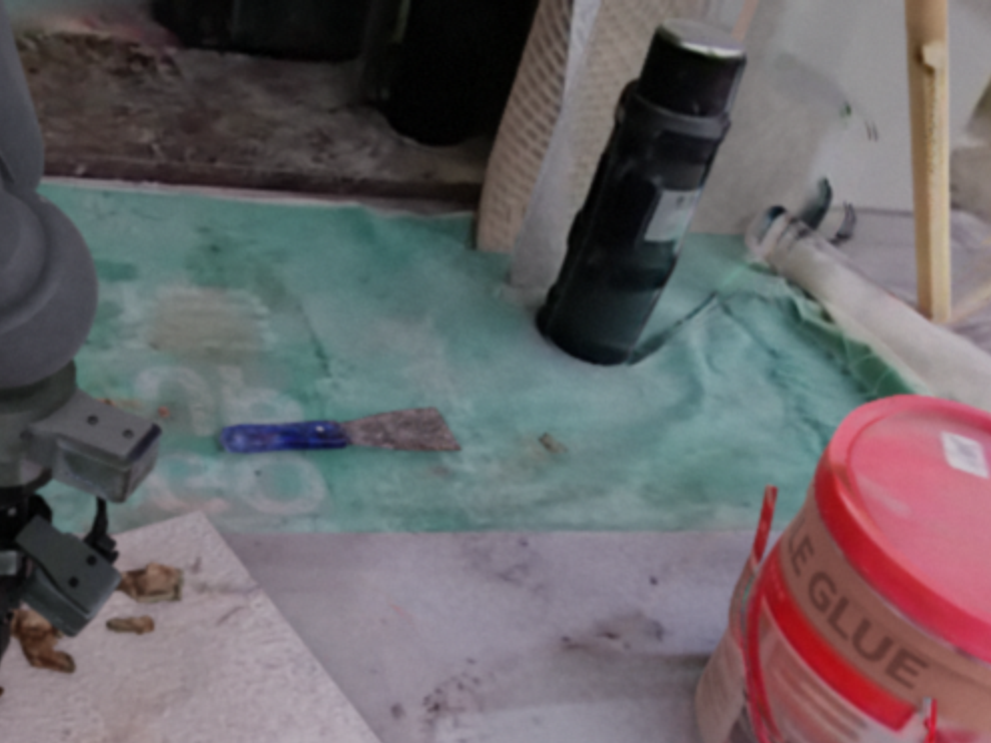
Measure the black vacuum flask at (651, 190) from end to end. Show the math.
True span ≈ 33.8 cm
Edges: (591, 364), (708, 26)
Span in the image = √((708 − 591)² + (364 − 26)²) = 358 px
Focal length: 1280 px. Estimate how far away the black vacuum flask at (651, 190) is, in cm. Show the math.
Depth = focal length × true span ÷ span in the image = 1280 × 33.8 ÷ 358 = 120.8 cm
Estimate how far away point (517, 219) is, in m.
1.430
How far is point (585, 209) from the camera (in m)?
1.318
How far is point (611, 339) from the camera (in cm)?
129.3
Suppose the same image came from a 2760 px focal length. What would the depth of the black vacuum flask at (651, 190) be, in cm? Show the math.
Depth = focal length × true span ÷ span in the image = 2760 × 33.8 ÷ 358 = 260.6 cm
